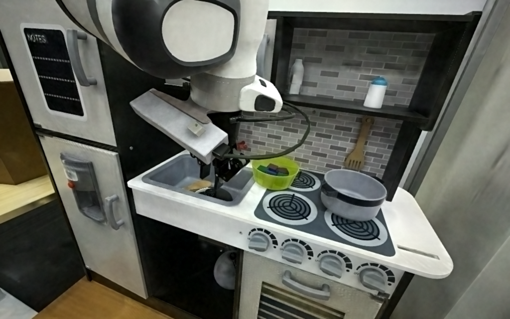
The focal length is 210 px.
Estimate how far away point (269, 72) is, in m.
0.451
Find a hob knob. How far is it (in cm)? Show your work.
Location: (296, 252)
Endpoints: (283, 251), (303, 255)
Apparent span = √((303 - 283)² + (255 - 251)²) = 20 px
Real span ≈ 3.8 cm
Depth = focal length × real span / apparent span = 210 × 3.8 / 20 = 39.9 cm
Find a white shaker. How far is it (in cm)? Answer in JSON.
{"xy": [377, 88], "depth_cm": 42.8}
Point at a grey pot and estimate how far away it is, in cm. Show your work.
Location: (348, 203)
Endpoints: (320, 187), (382, 203)
Apparent span = √((382 - 320)² + (203 - 187)²) = 64 px
Real span ≈ 12.0 cm
Depth = focal length × real span / apparent span = 210 × 12.0 / 64 = 39.4 cm
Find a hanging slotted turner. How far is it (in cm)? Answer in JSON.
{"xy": [357, 160], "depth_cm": 57.2}
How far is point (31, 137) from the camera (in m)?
0.701
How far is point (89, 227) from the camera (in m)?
0.641
